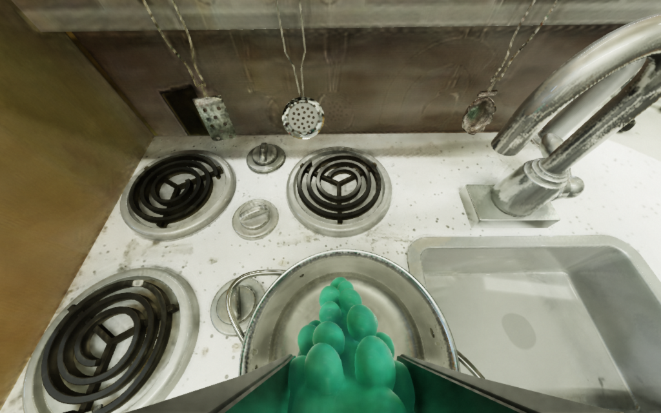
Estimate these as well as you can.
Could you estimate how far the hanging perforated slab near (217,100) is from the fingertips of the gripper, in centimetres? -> 25.8 centimetres
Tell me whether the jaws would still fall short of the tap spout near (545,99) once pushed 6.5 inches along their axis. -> No
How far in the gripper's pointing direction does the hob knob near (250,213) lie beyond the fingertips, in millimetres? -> 177 millimetres
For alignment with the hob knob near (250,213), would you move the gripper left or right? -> Left
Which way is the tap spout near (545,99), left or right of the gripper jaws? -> Right
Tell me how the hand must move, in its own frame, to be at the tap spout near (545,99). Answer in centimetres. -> Right by 11.9 centimetres, up by 10.5 centimetres and forward by 7.7 centimetres
